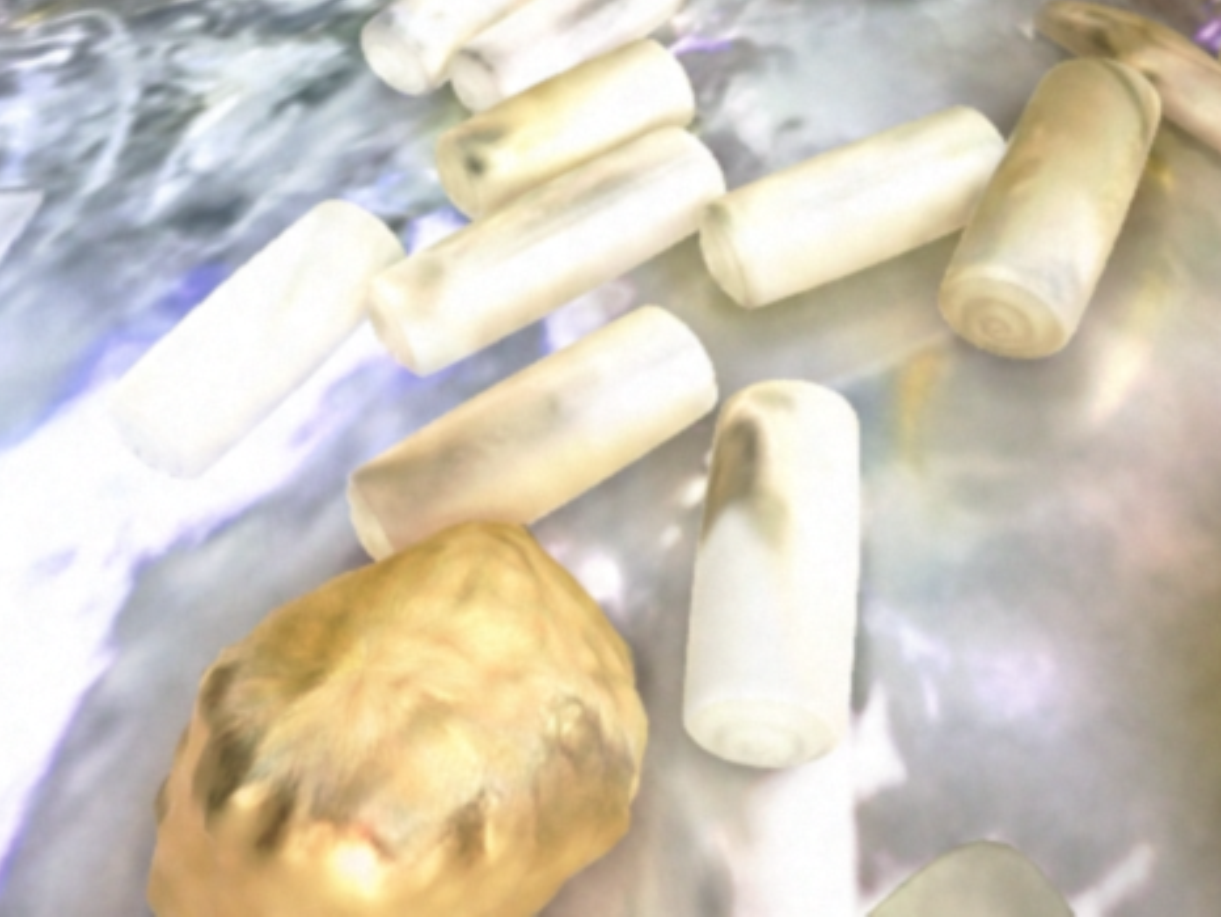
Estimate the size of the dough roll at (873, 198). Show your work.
Real size ≈ 16.6 cm
Edges: (707, 262), (1005, 148)
Apparent size = √((1005 − 707)² + (262 − 148)²) = 319 px
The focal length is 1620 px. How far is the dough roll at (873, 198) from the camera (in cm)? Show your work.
Depth = focal length × real size ÷ apparent size = 1620 × 16.6 ÷ 319 = 84.3 cm
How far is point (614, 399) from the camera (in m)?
0.752
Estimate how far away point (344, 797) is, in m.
0.569
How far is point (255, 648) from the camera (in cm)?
63.6
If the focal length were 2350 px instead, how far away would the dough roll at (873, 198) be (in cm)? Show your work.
Depth = focal length × real size ÷ apparent size = 2350 × 16.6 ÷ 319 = 122.3 cm
